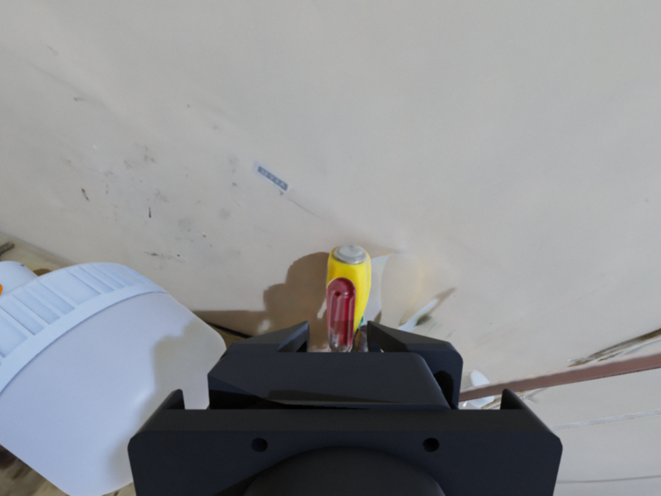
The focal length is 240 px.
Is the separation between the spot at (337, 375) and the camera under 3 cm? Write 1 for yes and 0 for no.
0

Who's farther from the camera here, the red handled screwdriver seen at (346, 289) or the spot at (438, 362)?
The red handled screwdriver seen at (346, 289).

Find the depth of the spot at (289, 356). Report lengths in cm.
~8.0 cm.

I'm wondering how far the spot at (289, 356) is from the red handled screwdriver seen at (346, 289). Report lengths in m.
~0.076 m.

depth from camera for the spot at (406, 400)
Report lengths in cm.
~6.2 cm.

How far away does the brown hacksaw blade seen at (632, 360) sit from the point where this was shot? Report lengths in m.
~0.093 m.

